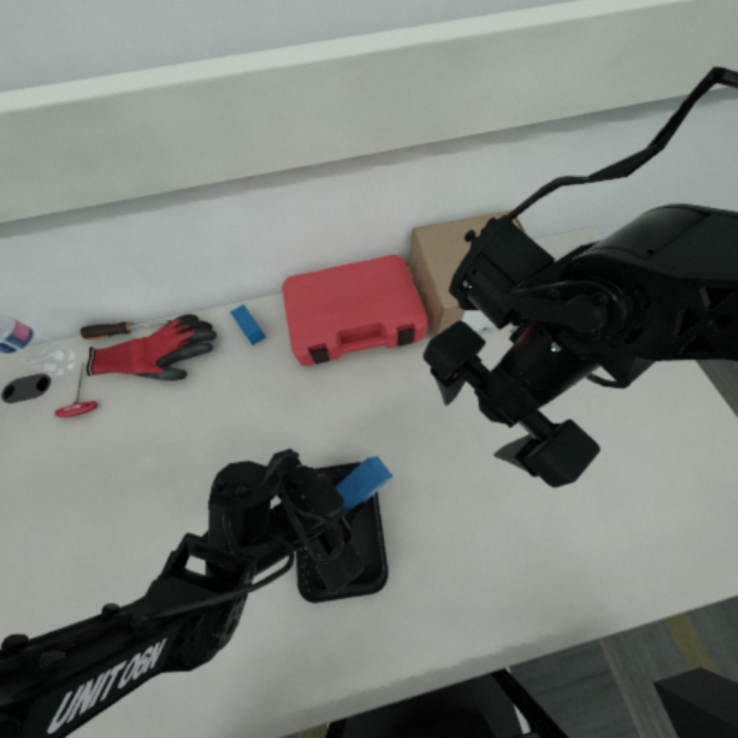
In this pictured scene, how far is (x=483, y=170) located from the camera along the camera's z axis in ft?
2.196

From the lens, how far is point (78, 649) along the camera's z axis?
17.1 cm

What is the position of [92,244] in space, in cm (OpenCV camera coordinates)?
(-49.2, -21.4, 61.0)

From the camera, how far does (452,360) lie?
1.078ft

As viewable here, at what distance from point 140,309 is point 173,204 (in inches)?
11.53

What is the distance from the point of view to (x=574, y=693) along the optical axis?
0.957 metres

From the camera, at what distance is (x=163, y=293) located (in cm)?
73.9

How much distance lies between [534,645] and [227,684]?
18.45 inches

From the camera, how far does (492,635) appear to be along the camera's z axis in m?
0.472

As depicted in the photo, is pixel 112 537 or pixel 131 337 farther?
pixel 131 337

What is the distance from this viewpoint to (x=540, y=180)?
0.721m

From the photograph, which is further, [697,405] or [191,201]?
[697,405]

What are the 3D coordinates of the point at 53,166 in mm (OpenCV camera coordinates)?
(-419, -263, 464)

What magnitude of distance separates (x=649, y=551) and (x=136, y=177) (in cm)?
99.0

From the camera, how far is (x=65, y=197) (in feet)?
1.633

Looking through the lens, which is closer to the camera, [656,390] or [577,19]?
[577,19]

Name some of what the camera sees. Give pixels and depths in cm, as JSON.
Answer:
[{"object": "blue block", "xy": [363, 486], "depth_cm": 45.8}, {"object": "red tool case", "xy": [367, 289], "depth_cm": 71.7}]

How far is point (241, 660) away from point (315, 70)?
0.836 m
